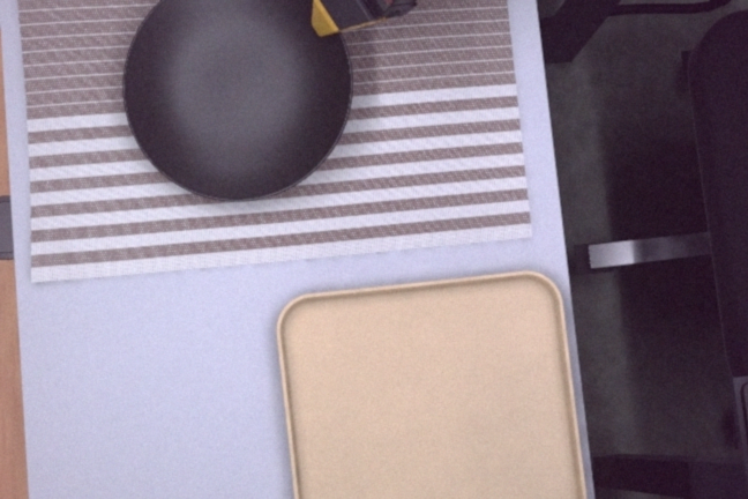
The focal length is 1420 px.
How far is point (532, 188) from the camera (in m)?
1.337
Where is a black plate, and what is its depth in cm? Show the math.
Position in the image: (229, 88)
Edge pixels: (123, 101), (352, 101)
Span in the image = 352 - 123 = 229 px
True span ~ 20.7 cm
Depth = focal length * true span / span in the image = 1420 * 20.7 / 229 = 128.4 cm
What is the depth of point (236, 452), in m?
1.270
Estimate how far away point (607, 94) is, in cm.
210.2
